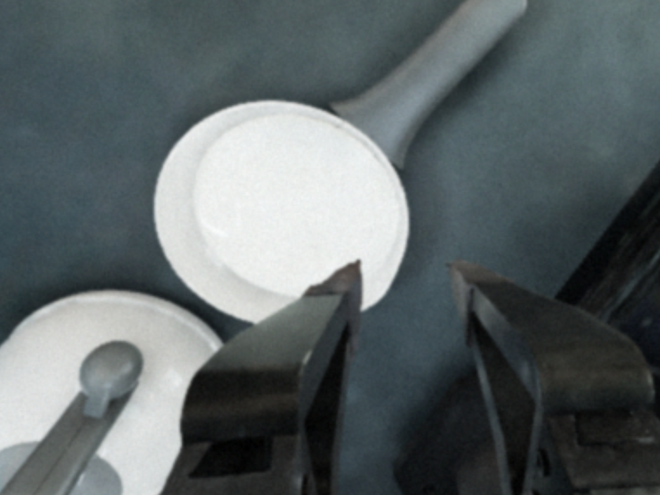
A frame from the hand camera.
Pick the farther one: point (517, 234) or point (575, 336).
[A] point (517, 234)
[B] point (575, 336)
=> [A] point (517, 234)
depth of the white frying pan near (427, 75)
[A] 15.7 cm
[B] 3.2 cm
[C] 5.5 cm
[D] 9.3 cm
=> [A] 15.7 cm
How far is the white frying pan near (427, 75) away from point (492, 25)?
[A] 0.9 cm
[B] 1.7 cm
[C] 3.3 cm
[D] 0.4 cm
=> [C] 3.3 cm
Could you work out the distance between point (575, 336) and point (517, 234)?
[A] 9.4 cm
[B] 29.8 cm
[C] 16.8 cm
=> [C] 16.8 cm
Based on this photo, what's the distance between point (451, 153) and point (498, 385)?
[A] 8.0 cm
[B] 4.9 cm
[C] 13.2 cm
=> [C] 13.2 cm
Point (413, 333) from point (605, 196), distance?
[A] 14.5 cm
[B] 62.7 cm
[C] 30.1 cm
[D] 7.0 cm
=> [A] 14.5 cm
